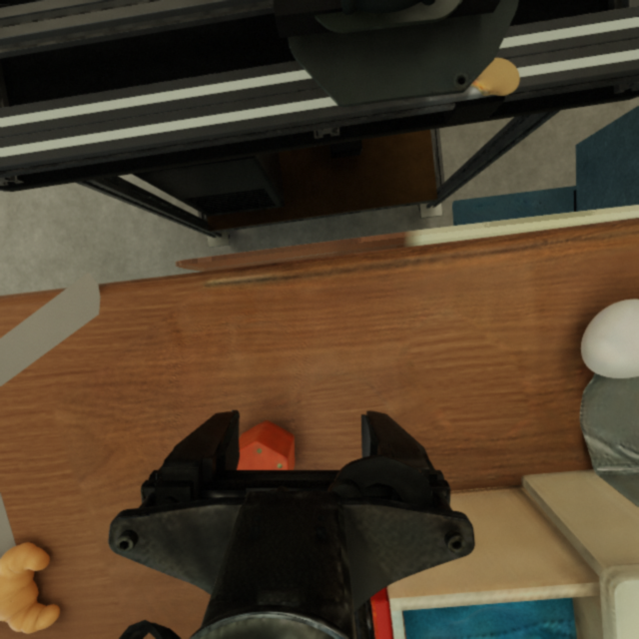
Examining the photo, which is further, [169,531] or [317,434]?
[317,434]

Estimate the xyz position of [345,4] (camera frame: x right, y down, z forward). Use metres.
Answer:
(0.015, -0.177, 0.214)

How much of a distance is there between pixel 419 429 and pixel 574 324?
129mm

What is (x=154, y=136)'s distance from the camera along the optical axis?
26.4cm

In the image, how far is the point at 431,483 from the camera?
124mm

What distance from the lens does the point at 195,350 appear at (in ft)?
0.902

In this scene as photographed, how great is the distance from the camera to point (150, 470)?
284 mm

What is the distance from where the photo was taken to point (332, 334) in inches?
10.65

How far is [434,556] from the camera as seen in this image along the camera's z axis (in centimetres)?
10.7

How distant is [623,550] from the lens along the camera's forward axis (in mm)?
193

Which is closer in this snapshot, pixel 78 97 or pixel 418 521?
pixel 418 521

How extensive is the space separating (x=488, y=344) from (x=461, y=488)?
0.349ft

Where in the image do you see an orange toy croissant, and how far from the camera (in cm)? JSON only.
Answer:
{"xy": [18, 592], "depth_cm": 28.0}

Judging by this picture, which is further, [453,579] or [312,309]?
[312,309]

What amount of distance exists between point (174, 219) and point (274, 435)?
50.7cm

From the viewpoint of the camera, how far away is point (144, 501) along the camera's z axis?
0.119 metres

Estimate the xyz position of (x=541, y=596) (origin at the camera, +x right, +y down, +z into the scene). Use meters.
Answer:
(0.110, 0.137, 0.189)
